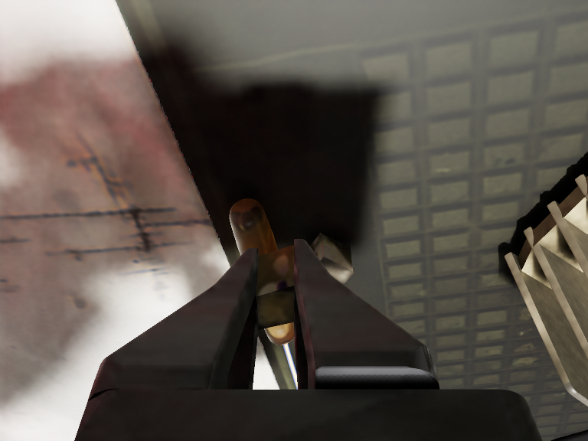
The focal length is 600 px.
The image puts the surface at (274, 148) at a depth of 204 mm.
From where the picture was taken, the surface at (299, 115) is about 195 mm away.
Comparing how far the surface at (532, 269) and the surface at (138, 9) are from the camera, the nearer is the surface at (138, 9).
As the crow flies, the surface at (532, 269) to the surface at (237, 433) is 172 mm.
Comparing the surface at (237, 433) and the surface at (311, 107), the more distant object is the surface at (311, 107).
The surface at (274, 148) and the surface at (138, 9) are 62 mm apart.
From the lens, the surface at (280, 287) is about 161 mm away.
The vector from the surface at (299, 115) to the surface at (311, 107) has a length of 5 mm.
